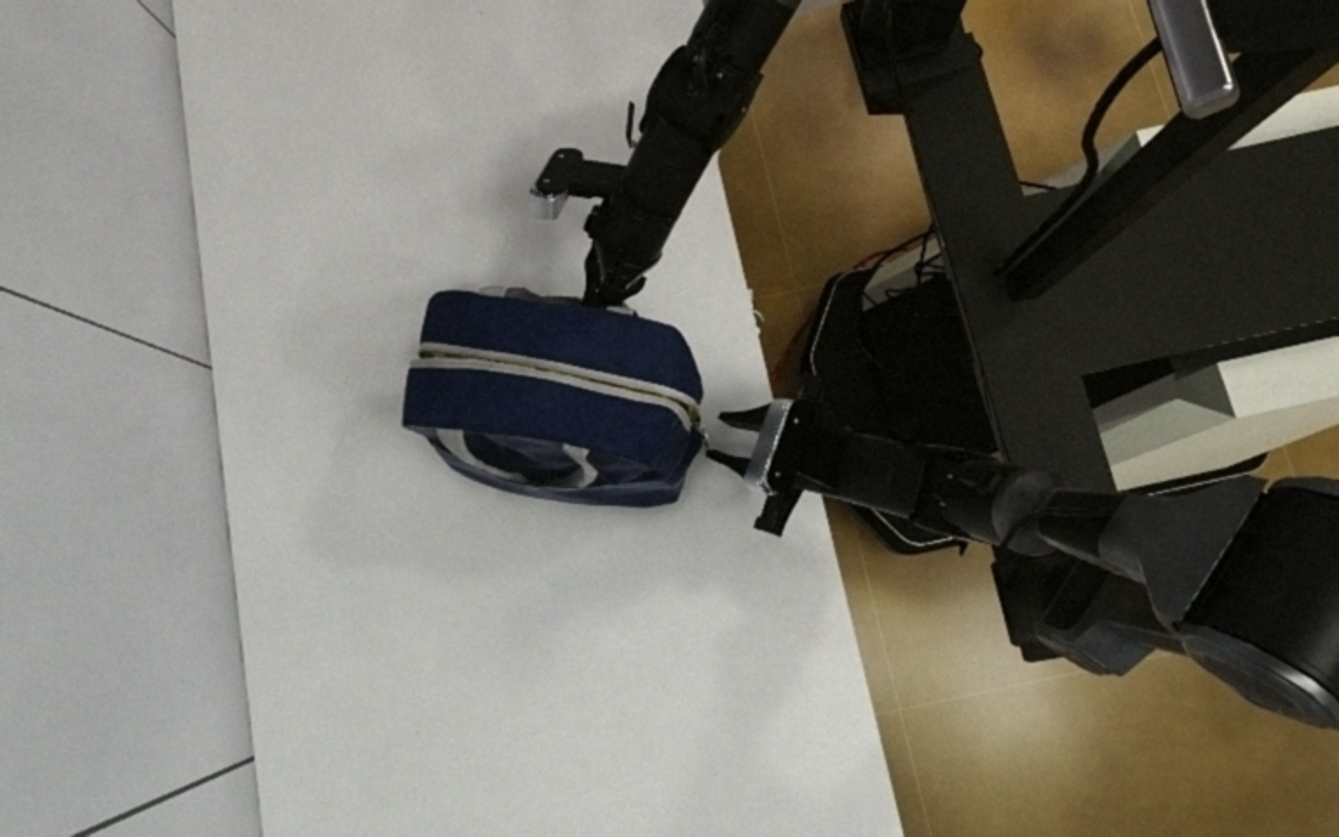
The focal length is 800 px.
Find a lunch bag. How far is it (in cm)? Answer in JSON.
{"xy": [508, 428], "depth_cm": 60.6}
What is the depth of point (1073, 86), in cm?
167.1
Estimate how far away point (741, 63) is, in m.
0.559
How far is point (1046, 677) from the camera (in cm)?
147.9
